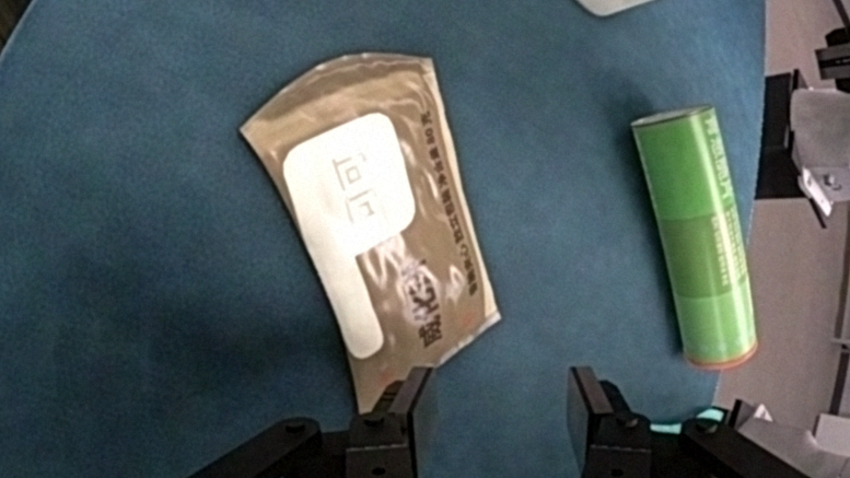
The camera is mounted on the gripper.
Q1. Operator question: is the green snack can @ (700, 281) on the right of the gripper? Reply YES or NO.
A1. YES

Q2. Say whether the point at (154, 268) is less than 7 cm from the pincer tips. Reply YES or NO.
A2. NO

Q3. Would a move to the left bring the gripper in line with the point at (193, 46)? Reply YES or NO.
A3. YES

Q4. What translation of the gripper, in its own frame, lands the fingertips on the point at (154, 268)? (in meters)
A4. 0.153 m to the left, 0.035 m up, 0.033 m forward

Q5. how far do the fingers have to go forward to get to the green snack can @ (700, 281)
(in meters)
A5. 0.206 m

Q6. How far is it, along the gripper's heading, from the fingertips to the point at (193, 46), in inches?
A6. 2.0 in

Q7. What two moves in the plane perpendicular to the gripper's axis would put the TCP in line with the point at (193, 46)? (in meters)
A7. 0.144 m to the left, 0.137 m up

